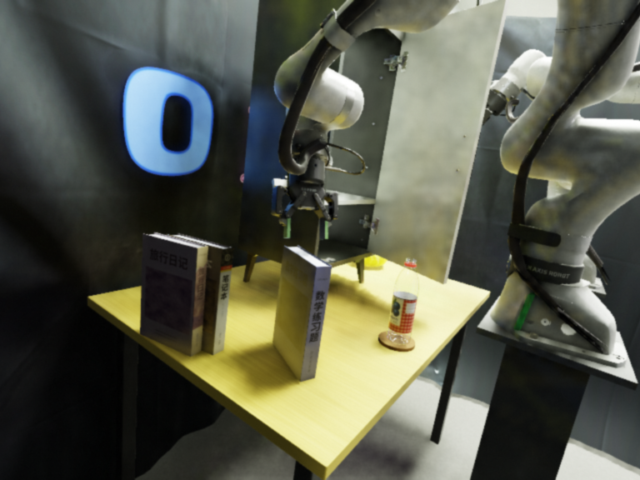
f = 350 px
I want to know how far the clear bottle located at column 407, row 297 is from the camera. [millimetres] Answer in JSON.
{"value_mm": 871}
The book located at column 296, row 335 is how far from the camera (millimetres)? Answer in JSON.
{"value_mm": 744}
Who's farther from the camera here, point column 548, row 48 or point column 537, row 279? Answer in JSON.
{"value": "point column 548, row 48"}
